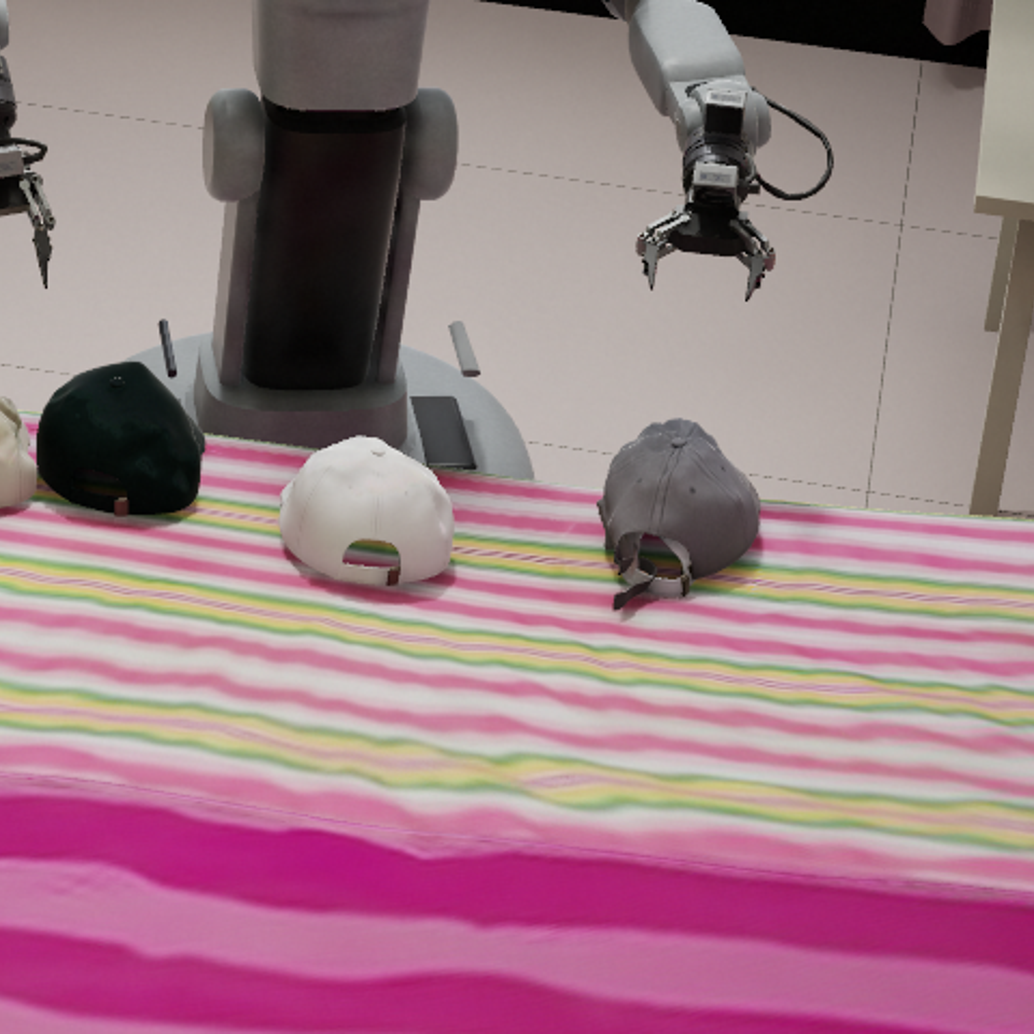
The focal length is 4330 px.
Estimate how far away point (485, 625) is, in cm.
432.8
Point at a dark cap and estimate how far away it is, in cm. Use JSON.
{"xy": [123, 429], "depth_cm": 446.5}
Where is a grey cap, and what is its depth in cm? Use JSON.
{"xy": [679, 494], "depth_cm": 440.2}
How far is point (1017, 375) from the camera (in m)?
5.487
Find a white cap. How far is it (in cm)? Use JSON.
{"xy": [317, 500], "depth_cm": 437.3}
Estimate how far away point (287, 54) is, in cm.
467.9
